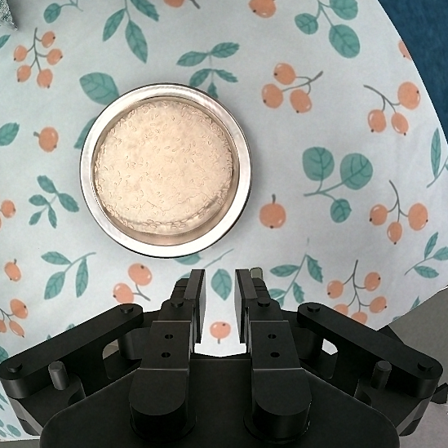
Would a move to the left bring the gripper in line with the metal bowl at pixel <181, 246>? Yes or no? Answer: Yes
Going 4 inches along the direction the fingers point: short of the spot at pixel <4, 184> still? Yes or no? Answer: Yes
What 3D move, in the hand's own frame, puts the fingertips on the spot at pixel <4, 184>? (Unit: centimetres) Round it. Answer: The hand-frame displacement from the fingertips to the spot at pixel <4, 184> is 22 centimetres to the left, 5 centimetres up and 13 centimetres forward.
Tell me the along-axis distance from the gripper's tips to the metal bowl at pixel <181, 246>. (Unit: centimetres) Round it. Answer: The metal bowl at pixel <181, 246>: 9 centimetres.
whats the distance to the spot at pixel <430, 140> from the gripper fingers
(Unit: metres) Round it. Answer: That's about 0.27 metres.
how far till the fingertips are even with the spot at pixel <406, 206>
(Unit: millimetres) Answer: Roughly 126 millimetres.
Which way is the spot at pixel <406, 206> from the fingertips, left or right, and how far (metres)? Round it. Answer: Roughly 0.19 metres to the right for the spot at pixel <406, 206>.
